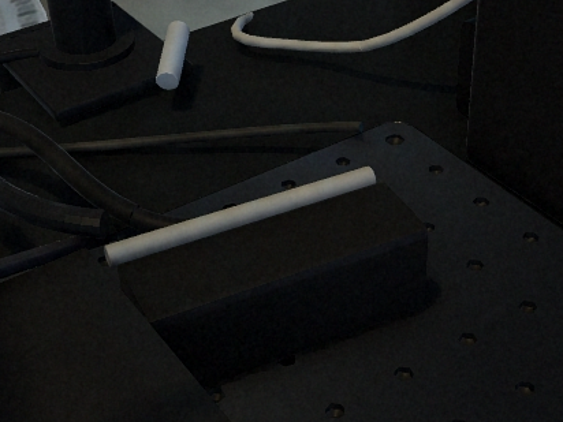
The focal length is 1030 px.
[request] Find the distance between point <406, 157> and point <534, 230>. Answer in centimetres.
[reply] 6.2
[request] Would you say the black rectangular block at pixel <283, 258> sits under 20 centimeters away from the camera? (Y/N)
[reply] N.
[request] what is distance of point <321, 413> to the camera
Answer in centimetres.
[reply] 30.0
